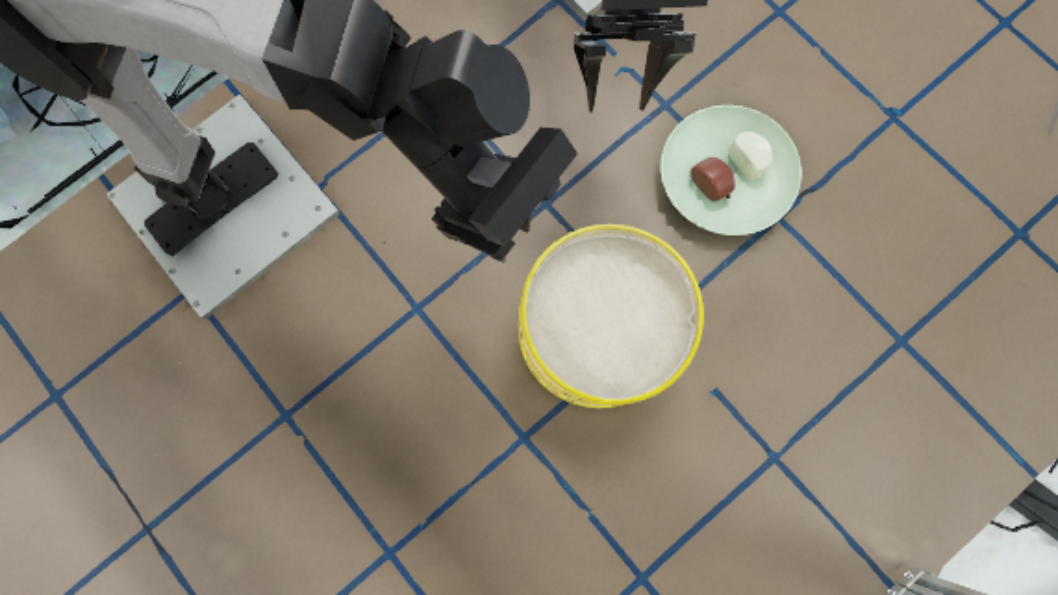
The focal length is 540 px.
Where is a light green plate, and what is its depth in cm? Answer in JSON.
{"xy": [679, 156], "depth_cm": 80.3}
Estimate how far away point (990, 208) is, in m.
0.786
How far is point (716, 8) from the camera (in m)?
0.850
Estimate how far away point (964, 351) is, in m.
0.754
